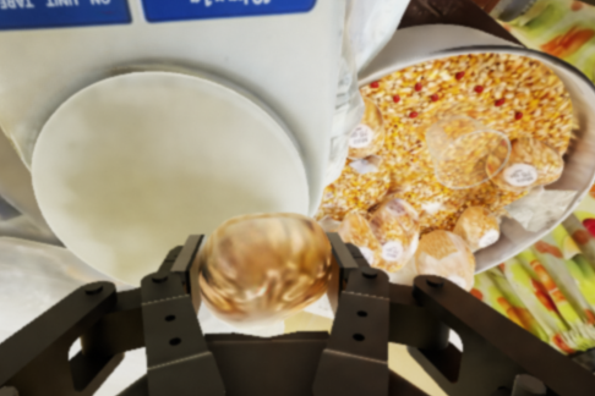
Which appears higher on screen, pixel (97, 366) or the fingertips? The fingertips
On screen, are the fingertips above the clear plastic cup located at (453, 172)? No
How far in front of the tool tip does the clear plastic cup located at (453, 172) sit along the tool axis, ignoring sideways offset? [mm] 264 millimeters
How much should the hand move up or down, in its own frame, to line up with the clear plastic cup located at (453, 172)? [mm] Down 17 millimeters
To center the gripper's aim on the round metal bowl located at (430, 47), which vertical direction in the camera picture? Up
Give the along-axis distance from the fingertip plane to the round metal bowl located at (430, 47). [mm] 195 millimeters
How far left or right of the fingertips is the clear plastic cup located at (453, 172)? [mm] Right 226 millimeters
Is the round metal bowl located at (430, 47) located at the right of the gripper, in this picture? Yes
